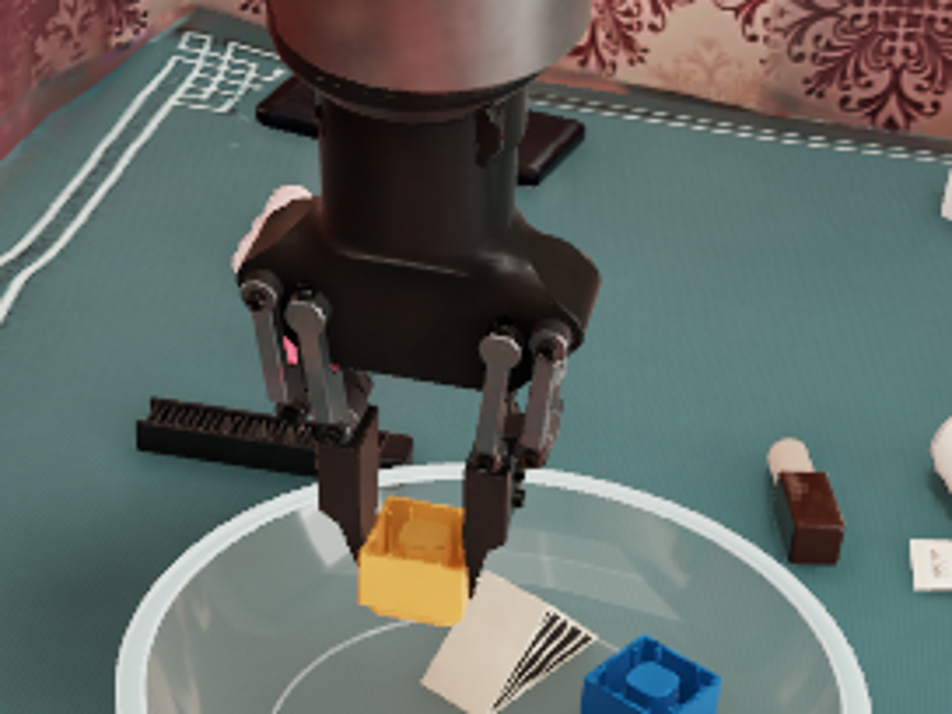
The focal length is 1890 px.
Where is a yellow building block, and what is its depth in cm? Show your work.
Position in the image: (428, 575)
Edges: (406, 619), (427, 504)
Size in the image = √((427 - 406)² + (619 - 504)²) = 117 px
Real size ≈ 3.7 cm
Depth = focal length × real size / size in the image = 1890 × 3.7 / 117 = 59.8 cm
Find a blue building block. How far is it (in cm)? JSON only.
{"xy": [614, 698], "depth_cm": 59.1}
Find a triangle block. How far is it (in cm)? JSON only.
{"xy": [498, 649], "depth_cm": 61.8}
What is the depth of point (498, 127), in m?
0.44
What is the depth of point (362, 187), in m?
0.45
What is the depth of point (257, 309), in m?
0.49
